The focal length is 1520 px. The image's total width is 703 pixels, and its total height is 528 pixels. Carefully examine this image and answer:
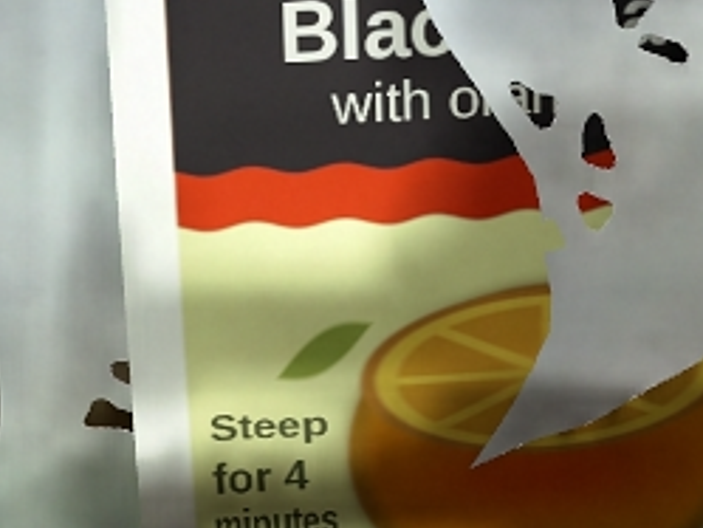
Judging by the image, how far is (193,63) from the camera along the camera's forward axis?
0.12 metres

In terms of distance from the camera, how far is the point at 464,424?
0.12 metres

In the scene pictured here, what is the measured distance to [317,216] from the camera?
117 mm

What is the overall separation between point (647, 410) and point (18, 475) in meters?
0.05

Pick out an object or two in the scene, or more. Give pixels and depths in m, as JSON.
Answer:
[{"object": "tea bag packet", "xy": [249, 142], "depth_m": 0.116}]

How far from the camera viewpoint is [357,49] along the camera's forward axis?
0.12 metres

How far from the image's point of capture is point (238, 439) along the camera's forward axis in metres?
0.12

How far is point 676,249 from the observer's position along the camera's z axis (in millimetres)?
117

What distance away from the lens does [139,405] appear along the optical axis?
0.12 metres

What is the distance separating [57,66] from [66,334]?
0.02 metres

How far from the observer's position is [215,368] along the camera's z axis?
0.394ft

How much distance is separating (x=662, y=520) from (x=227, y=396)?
0.04 meters

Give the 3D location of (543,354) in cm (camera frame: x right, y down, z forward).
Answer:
(1.5, 0.7, 12.0)

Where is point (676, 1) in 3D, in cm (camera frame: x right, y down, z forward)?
(2.4, -1.9, 11.3)
